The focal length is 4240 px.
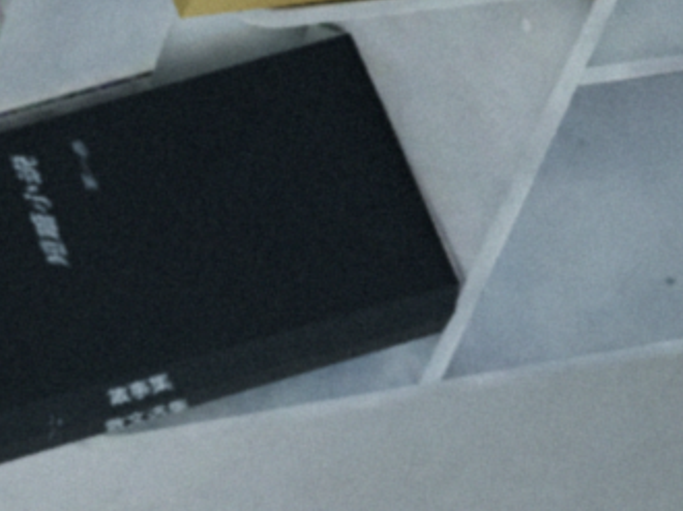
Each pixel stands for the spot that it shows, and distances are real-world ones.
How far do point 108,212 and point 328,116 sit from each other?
0.387ft

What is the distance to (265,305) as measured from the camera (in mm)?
1918

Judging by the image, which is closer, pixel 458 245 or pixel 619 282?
pixel 458 245

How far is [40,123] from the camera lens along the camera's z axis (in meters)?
1.952

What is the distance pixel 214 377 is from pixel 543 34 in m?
0.217

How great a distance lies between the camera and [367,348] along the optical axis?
76.56 inches

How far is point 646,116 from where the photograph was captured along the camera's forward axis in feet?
7.115

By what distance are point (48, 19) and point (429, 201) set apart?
19.5cm

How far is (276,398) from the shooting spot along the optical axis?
1.955 metres

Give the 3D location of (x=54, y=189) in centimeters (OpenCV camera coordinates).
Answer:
(-13.1, -3.0, 193.3)

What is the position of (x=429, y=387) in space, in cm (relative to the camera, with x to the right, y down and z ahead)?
(4.1, 6.2, 199.5)

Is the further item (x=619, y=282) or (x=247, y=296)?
(x=619, y=282)

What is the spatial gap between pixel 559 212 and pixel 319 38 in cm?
16.2

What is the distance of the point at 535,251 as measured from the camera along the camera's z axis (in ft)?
6.807

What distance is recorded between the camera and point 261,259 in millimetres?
1930

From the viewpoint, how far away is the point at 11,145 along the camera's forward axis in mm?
1943

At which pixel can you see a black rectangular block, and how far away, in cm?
[121, 241], 192.2 cm

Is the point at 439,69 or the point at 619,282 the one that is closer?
the point at 439,69
